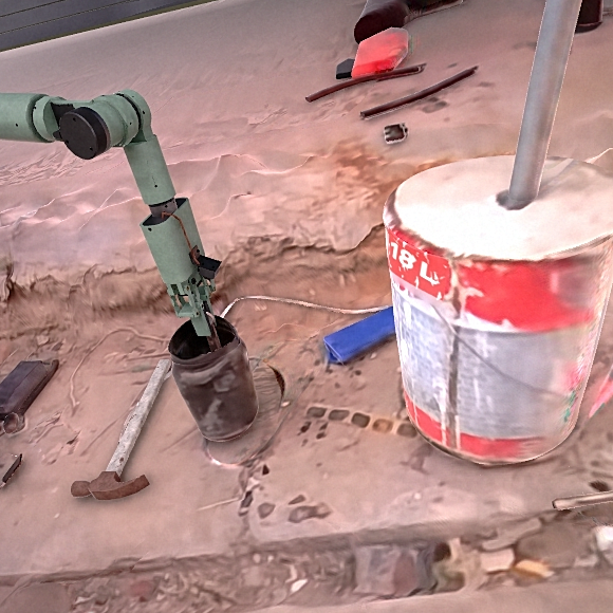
Could you figure out which of the black jar at 227,407 and the black box at 14,390 is farther away?
The black box
Where along the depth axis is the blue block at 353,341, counting from the camera (mm)?
1007 mm
dist the black jar at 227,407 to the black box at 14,390 (mm)?
495 mm
How far into the scene is pixel 203,414, counting from the camera (mm)?
869 mm
What's the distance from my viewpoint to the translucent red block at 383,53 (mm)?
1591 mm
What's the distance from my viewpoint to pixel 457,388 (mm)?
693 mm
